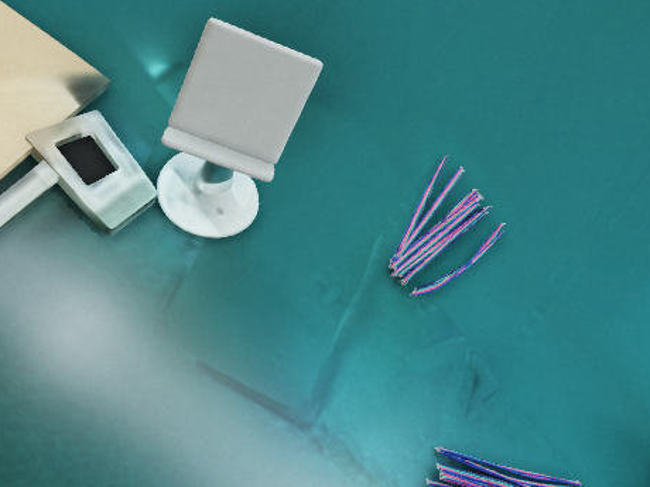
Give the depth of point (9, 211) relative to the camera.
61 centimetres
distance from camera to the white rectangular housing at (69, 141)?
64 centimetres
I need the actual distance from the white phone stand at (245, 92) to point (264, 72), not the on-screen one.
2 centimetres
Find the depth of the white phone stand at (245, 92).
57 centimetres
how far is point (93, 68) from the white rectangular housing at (69, 141) in real life
6 centimetres
Assess if point (264, 72) is at a larger distance from the camera than point (242, 175). Reply YES or NO.
NO
What's the 3D distance point (219, 199) to point (242, 175)?
3 centimetres
the depth at point (117, 151)?
65 centimetres
